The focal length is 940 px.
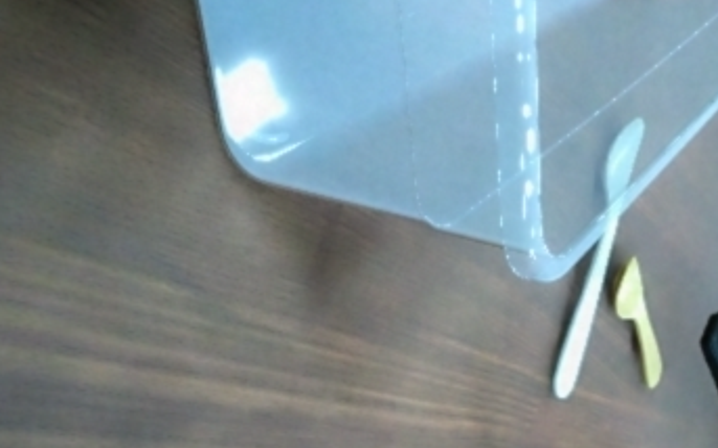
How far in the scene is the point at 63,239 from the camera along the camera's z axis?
23.0cm

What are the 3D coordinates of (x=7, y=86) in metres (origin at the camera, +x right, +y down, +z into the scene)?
(-0.071, -0.028, 0.212)

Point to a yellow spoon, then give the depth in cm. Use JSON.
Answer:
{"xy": [624, 308], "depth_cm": 56.2}

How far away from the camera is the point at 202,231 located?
0.27 meters

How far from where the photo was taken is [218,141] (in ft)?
0.87

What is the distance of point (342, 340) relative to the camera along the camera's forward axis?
32.7 cm

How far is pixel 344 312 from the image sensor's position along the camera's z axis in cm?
32.6

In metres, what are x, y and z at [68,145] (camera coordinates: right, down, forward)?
(-0.064, -0.018, 0.226)

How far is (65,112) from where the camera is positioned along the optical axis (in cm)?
22.4

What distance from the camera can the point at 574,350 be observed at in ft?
1.61

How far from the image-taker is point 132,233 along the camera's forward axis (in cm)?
24.5
